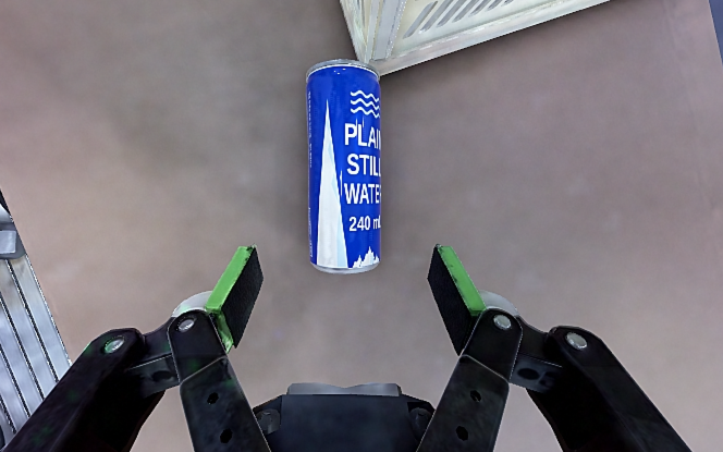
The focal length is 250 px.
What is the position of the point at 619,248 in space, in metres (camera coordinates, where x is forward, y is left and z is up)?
(0.226, -0.214, -0.018)

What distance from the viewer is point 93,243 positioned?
0.643 feet

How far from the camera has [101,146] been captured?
0.617 feet

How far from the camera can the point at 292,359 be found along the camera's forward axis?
0.716ft

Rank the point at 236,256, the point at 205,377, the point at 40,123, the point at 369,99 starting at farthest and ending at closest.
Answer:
the point at 40,123 → the point at 369,99 → the point at 236,256 → the point at 205,377

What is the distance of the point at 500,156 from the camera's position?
0.211m

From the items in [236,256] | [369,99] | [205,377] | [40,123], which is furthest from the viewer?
[40,123]

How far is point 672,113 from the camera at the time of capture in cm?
21.7

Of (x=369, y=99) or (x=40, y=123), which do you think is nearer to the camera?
(x=369, y=99)

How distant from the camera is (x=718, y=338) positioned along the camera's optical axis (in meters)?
0.241

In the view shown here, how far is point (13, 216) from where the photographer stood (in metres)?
0.189

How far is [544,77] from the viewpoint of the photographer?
207 mm

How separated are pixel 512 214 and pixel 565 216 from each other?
4.5cm

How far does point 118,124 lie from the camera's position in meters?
0.187

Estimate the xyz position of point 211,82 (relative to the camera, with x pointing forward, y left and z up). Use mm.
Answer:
(189, 123, 117)

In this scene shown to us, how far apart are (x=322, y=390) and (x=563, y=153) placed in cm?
25.1

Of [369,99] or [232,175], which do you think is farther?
[232,175]

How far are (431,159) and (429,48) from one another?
0.079 m

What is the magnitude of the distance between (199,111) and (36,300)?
1.354 ft

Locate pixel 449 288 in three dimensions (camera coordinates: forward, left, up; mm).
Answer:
(105, -34, -25)

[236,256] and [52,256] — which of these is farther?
[52,256]

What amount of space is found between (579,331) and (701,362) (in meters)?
0.291

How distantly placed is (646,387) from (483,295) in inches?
10.66
